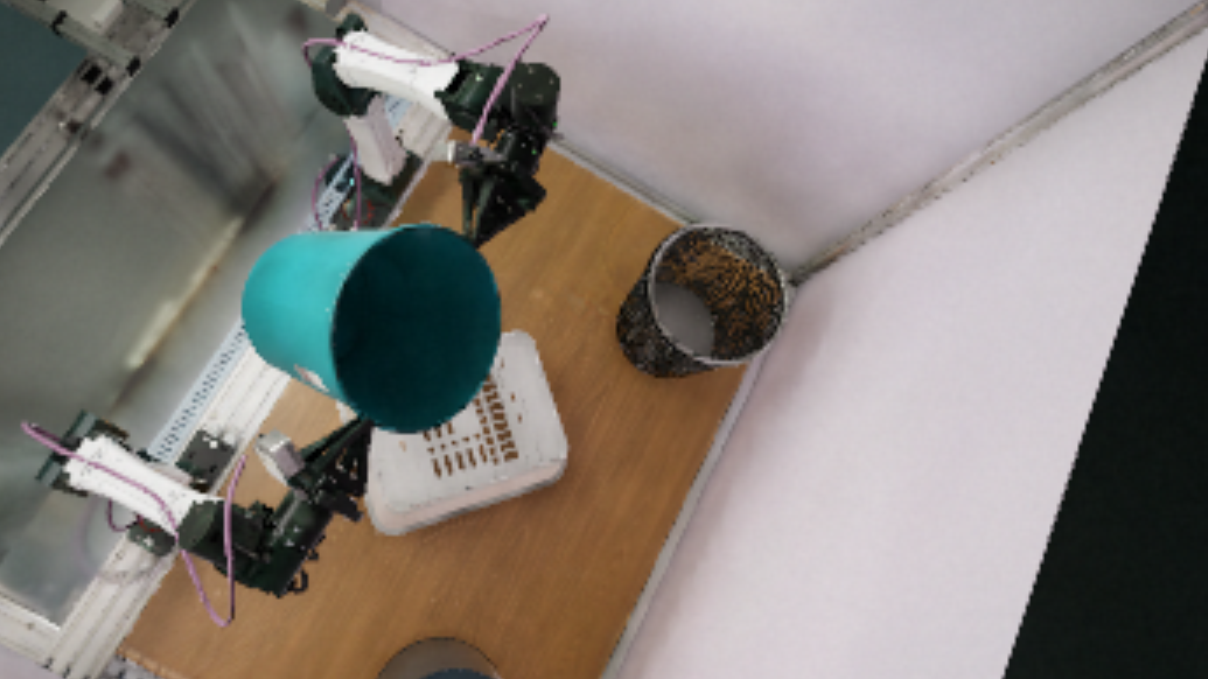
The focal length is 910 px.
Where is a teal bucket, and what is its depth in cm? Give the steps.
Position in the image: (383, 341)
Edges: (245, 329), (499, 329)
Size in pixels = 499 - 245 = 254 px
Real size ~ 32.0 cm
Depth = focal length * real size / size in pixels = 910 * 32.0 / 254 = 114.6 cm
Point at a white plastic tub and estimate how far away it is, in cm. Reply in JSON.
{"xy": [397, 474], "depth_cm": 139.6}
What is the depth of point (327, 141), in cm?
165.6
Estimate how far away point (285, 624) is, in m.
1.452
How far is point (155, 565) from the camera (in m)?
1.436
